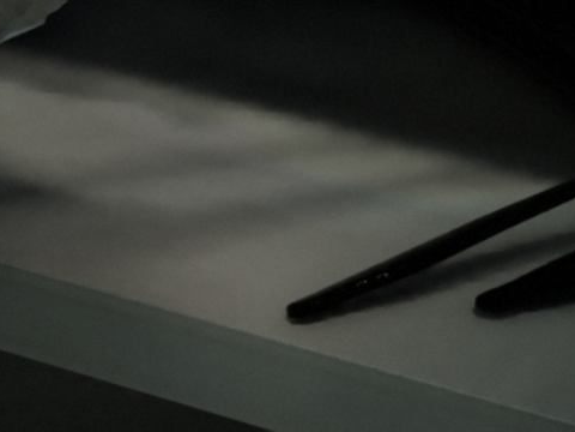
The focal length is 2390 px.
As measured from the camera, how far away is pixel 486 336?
1.425 ft

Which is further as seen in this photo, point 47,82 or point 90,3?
point 90,3

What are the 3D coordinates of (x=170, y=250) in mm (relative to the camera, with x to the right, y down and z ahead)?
(-22, 7, 457)

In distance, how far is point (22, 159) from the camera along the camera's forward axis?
0.491m

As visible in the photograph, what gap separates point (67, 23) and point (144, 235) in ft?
0.376

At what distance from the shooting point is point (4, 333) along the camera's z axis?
45.4 cm

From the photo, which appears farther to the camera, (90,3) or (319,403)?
(90,3)

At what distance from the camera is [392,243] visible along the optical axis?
46.7 cm

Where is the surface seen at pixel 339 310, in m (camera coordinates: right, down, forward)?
(0.010, 0.017, 0.440)

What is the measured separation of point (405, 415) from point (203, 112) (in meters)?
0.120

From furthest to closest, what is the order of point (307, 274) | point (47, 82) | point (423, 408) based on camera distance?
point (47, 82) → point (307, 274) → point (423, 408)

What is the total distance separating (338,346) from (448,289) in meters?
0.033

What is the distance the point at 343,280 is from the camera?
439 millimetres

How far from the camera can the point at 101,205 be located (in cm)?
47.3

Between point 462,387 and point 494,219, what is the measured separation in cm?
4.3

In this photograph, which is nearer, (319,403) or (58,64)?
(319,403)

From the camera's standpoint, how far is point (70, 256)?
0.452 metres

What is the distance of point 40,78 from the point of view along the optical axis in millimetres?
531

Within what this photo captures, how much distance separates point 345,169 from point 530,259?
51 millimetres

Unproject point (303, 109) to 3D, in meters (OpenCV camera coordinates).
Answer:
(0.004, -0.023, 0.525)

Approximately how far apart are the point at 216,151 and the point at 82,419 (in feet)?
1.633

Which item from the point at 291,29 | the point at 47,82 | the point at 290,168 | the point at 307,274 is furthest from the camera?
the point at 291,29

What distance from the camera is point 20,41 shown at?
55.0 centimetres
